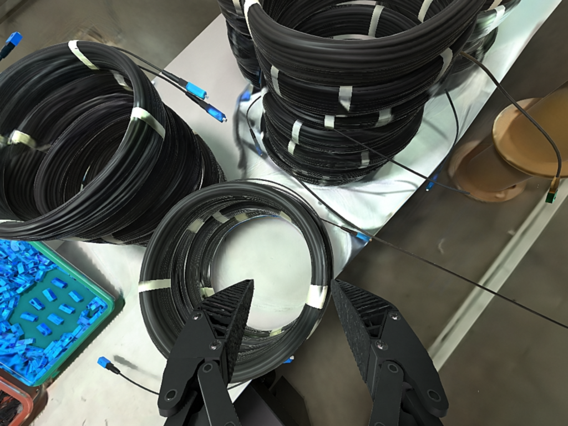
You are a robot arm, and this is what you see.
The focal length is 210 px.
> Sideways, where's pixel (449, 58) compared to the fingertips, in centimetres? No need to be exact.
I'd say 16 centimetres right.
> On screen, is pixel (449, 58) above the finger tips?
Yes.
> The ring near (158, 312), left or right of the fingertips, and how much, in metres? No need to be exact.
Just about 0.17 metres left.
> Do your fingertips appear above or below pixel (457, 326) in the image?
In the image, the fingertips are above pixel (457, 326).
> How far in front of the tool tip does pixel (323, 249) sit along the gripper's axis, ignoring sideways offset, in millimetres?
That'd be 75 millimetres.
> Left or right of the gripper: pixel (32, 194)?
Pretty sure it's left.
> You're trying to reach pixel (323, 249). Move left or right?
Easy: right.
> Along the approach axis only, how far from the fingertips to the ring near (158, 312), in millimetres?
Around 70 millimetres to go.
